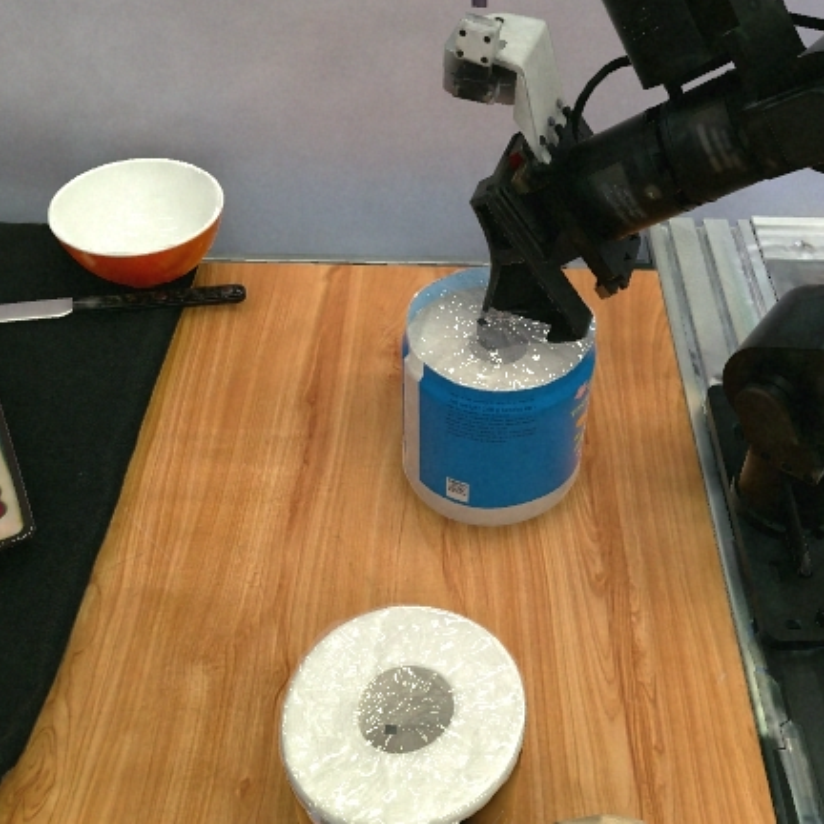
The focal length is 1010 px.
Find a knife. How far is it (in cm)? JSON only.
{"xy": [203, 298], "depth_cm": 72.8}
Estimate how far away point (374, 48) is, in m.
0.74
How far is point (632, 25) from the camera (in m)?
0.47
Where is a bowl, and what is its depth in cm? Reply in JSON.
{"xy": [145, 212], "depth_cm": 77.5}
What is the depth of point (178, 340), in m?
0.71
